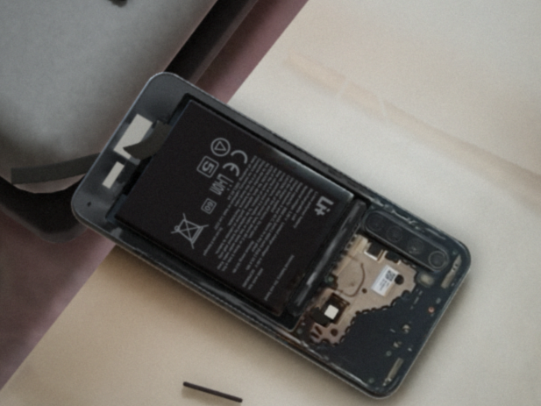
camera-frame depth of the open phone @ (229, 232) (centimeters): 90
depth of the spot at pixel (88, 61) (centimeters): 148
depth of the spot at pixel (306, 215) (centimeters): 91
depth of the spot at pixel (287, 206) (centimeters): 91
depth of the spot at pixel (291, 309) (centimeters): 90
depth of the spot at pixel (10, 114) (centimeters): 147
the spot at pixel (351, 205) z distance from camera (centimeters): 91
